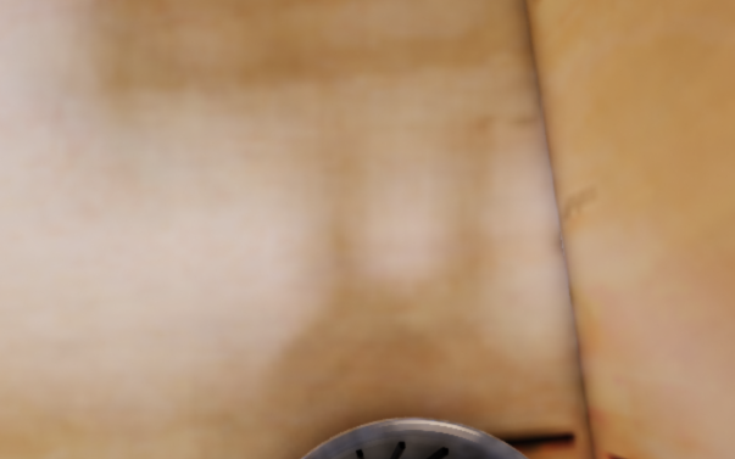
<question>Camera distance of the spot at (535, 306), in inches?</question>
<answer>I'd estimate 6.1 in.</answer>
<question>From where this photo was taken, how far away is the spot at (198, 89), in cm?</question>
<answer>About 15.1 cm from the camera.</answer>
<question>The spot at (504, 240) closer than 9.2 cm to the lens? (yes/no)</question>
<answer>No</answer>
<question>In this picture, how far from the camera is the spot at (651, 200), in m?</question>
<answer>Around 0.126 m.</answer>
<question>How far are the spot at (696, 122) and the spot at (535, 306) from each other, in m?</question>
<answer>About 0.061 m.</answer>
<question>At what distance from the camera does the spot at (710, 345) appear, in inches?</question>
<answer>I'd say 4.4 in.</answer>
